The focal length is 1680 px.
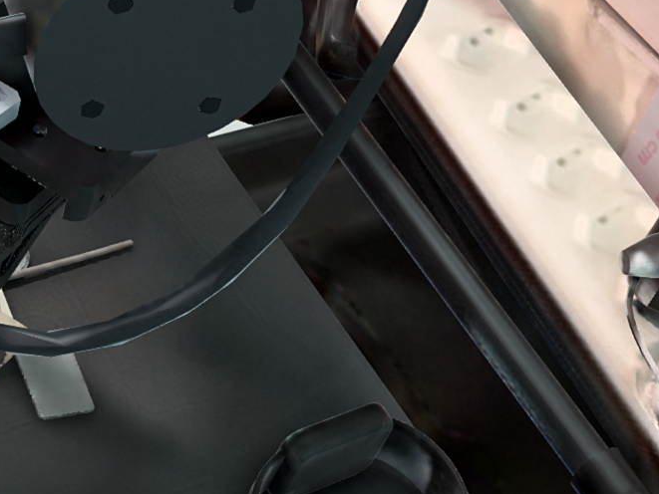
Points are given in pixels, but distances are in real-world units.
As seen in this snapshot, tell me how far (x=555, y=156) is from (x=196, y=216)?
13.7 centimetres

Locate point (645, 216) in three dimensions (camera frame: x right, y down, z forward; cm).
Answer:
(11.7, -1.1, 62.7)

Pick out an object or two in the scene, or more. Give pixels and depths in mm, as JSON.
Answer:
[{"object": "smartwatch", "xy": [438, 481], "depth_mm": 563}, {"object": "thin metal rod", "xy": [72, 259], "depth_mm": 591}]

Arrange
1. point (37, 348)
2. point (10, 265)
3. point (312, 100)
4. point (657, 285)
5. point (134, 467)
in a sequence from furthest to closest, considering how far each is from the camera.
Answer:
point (312, 100) → point (657, 285) → point (134, 467) → point (10, 265) → point (37, 348)

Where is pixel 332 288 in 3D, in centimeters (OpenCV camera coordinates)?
(0.2, 2.1, 86.8)

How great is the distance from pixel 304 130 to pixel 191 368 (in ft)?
1.14

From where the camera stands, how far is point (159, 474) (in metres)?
0.55

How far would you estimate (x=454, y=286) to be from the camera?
624 mm

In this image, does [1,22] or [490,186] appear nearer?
[1,22]

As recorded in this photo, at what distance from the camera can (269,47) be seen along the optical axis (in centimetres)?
34.5

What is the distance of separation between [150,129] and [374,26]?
1.055 ft

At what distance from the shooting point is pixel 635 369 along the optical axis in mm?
585

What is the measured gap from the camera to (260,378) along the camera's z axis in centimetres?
58.8

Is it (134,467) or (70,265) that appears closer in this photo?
(134,467)

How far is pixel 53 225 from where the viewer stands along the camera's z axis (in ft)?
1.98

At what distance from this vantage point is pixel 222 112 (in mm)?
355

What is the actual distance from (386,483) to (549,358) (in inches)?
3.57

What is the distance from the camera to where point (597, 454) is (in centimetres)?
58.6
